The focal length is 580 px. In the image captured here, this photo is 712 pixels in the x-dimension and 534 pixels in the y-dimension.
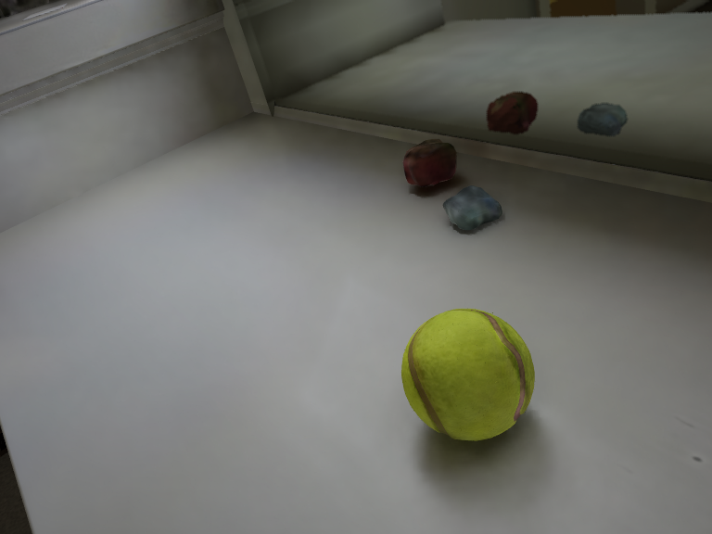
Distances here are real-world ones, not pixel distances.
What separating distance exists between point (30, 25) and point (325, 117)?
36.0 cm

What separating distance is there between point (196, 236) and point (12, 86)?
32.4cm

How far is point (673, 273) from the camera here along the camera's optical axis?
1.169 ft

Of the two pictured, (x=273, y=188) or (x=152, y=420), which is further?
(x=273, y=188)

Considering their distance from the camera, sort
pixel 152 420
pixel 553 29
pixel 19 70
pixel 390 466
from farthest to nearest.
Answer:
pixel 19 70 > pixel 553 29 > pixel 152 420 > pixel 390 466

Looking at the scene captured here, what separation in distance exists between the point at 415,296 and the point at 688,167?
0.683 feet

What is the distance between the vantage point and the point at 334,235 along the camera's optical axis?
1.665 feet

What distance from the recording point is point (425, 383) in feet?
0.875

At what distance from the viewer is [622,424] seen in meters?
0.279

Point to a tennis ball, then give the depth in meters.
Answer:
(489, 366), 0.258 meters

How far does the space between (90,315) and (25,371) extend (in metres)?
0.068

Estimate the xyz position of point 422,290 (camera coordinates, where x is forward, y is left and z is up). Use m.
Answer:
(0.408, -0.046, -0.016)

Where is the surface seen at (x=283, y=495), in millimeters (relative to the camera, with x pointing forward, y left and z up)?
(295, 37, -115)

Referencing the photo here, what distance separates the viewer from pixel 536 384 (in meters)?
0.312

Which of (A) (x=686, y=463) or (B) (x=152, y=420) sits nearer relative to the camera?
(A) (x=686, y=463)

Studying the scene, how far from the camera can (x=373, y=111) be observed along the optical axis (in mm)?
660

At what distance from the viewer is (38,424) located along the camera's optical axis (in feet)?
1.296

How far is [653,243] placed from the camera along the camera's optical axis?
15.15 inches
